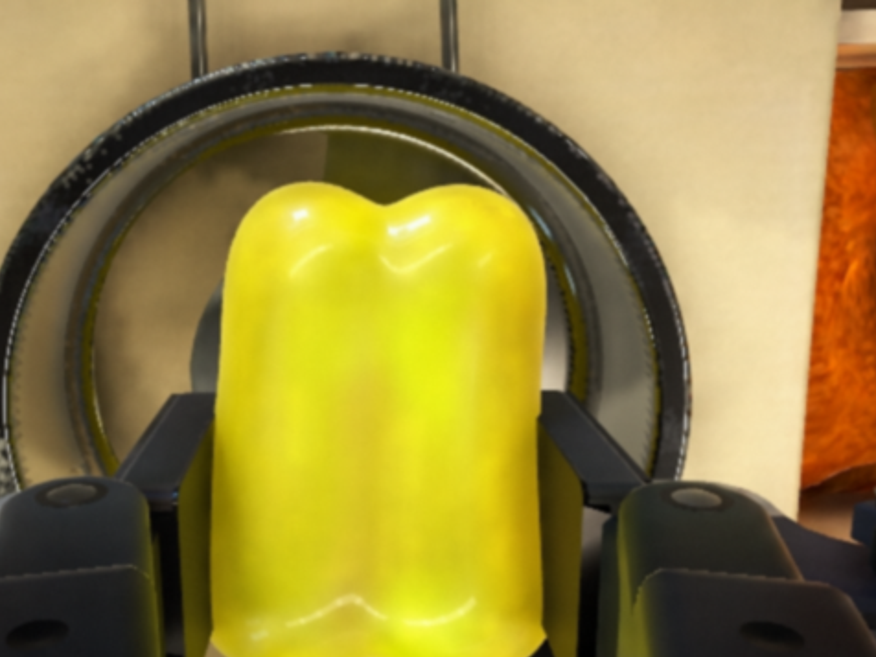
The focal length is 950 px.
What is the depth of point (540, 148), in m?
0.124
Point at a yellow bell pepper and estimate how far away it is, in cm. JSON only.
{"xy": [389, 313], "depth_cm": 10.1}
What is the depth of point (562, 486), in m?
0.095
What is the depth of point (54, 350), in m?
0.148
